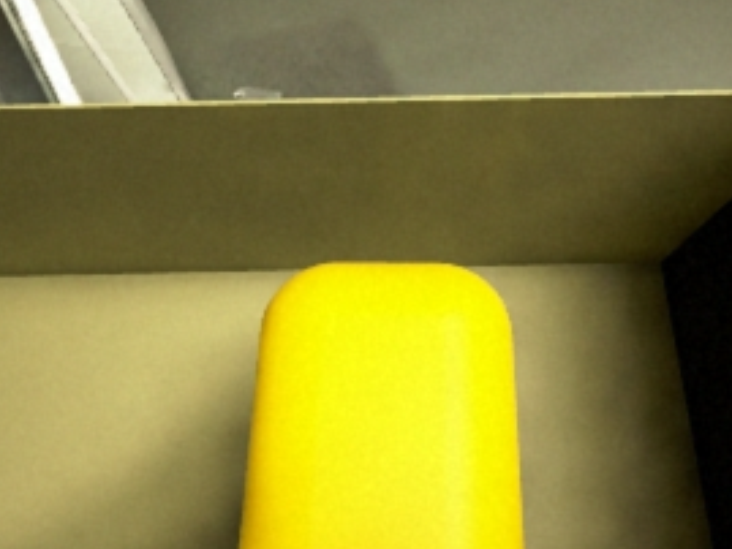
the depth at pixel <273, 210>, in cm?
~28.7cm
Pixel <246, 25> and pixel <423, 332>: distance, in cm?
~175.6cm
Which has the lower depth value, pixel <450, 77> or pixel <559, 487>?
Pixel <559, 487>
